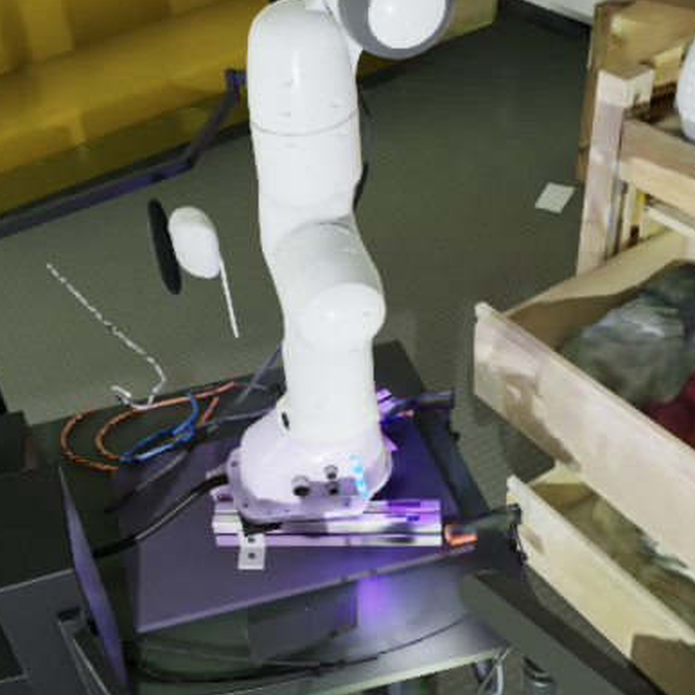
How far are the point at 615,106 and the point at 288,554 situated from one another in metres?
0.968

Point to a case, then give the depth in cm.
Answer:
(35,500), 101.6 cm

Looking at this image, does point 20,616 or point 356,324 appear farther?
point 356,324

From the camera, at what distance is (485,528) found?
1.330 metres

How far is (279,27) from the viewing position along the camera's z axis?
3.118 feet

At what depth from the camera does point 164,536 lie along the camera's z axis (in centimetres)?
136.0

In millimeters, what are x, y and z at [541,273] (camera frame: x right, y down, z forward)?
(563, -214, 3060)

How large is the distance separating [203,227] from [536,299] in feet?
2.307

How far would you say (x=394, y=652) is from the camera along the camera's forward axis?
3.987ft

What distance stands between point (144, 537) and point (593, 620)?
1.088 metres

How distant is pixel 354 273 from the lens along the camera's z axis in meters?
1.065

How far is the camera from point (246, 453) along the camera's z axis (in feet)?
4.303

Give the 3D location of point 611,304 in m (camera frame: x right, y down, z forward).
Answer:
(0.484, -0.078, 1.942)

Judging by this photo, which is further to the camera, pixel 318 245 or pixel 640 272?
pixel 640 272

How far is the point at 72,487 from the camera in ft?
4.789

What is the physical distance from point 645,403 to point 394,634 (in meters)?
0.731

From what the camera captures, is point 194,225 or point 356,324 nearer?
point 356,324

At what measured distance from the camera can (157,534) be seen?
1364 mm
